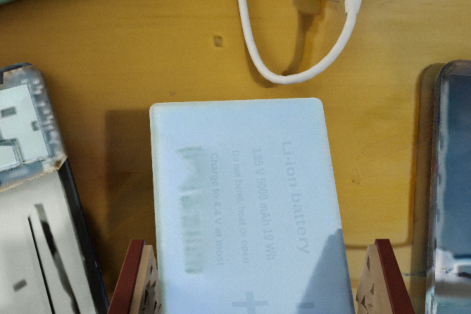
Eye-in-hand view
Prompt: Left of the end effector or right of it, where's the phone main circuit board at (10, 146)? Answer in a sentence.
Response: To grasp the phone main circuit board at (10, 146), the jaws have to slide left.

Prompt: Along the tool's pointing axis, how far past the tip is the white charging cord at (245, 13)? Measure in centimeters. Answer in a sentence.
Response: Along the gripper's pointing direction, the white charging cord at (245, 13) lies ahead of the fingertips by 13.3 centimeters.

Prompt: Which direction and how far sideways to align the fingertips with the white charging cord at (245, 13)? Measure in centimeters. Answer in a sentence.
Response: For the fingers to line up with the white charging cord at (245, 13), the hand should shift 0.5 centimeters left.

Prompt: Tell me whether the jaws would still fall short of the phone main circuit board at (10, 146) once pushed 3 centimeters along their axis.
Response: Yes

